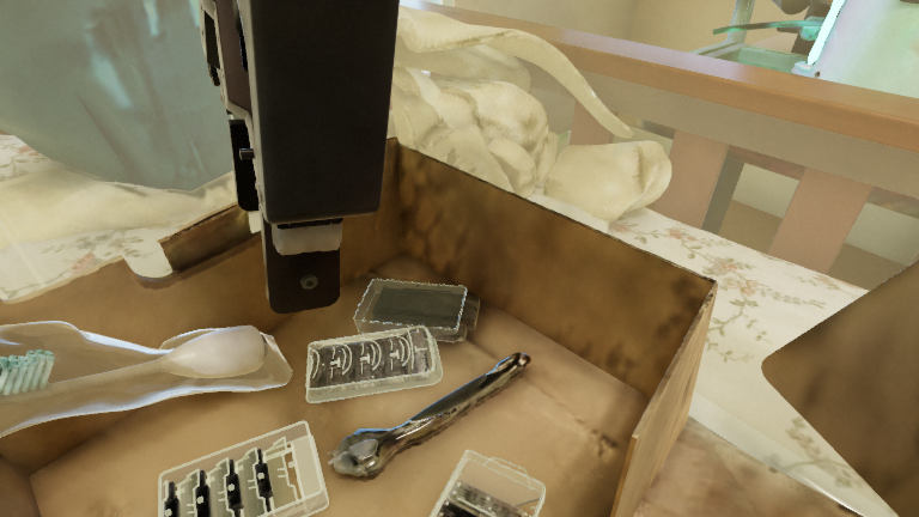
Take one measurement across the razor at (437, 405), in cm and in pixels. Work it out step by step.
Physical span ≈ 12.7 cm
Edge pixels: (336, 470), (523, 352)
Span in the image = √((523 − 336)² + (470 − 352)²) = 221 px
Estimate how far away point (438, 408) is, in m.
0.285
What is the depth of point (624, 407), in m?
0.297
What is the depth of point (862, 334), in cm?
20.8
